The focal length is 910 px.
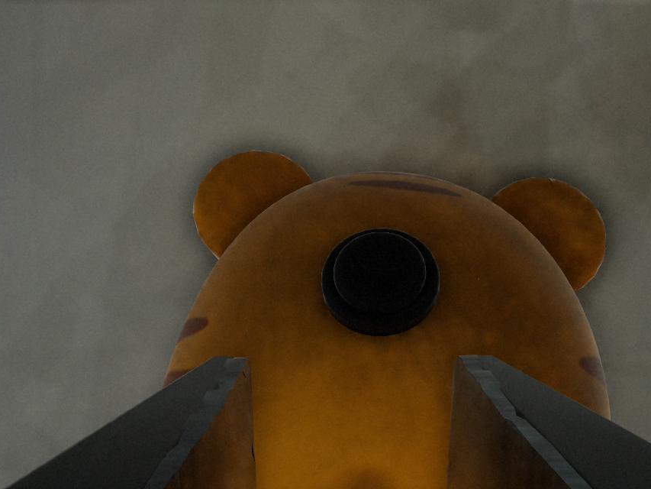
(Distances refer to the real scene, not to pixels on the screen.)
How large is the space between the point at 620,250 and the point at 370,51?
52 millimetres

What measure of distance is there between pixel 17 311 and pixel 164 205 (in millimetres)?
33

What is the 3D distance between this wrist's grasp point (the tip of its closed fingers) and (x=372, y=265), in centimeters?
2.2

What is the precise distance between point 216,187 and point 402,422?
0.05 meters

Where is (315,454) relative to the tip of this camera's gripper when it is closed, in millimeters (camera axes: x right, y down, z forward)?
(-3, 7, 16)

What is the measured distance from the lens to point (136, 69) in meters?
0.15

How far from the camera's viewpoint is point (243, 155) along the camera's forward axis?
0.13 m

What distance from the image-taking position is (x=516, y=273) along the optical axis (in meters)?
0.10

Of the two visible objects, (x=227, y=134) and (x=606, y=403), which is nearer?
(x=606, y=403)

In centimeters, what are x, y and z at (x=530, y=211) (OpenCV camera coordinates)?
(2.9, -0.5, 12.8)

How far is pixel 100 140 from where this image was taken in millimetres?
154

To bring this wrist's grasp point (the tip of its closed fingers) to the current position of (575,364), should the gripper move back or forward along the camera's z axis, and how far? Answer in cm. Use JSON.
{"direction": "forward", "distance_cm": 2.6}

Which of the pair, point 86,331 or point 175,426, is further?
point 86,331

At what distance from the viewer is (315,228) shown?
103 millimetres

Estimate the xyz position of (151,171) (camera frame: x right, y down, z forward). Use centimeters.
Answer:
(-3.0, -1.2, 15.5)

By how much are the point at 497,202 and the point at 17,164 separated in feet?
0.27

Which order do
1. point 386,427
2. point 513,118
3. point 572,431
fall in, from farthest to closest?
point 513,118 → point 386,427 → point 572,431

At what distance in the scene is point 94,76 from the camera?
15.2 cm

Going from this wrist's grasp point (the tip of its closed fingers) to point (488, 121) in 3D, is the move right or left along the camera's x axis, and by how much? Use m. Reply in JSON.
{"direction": "right", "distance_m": 0.024}

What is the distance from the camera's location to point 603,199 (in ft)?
0.48

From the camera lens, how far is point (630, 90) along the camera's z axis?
14.4 cm

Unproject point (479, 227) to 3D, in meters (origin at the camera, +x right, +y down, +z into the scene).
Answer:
(0.018, -0.002, 0.104)

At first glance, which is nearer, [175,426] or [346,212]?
[175,426]

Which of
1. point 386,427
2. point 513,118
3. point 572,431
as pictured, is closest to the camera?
point 572,431

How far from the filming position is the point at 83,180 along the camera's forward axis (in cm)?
15.6

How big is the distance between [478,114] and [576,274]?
0.03 meters

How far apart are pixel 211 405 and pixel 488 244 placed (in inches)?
2.13
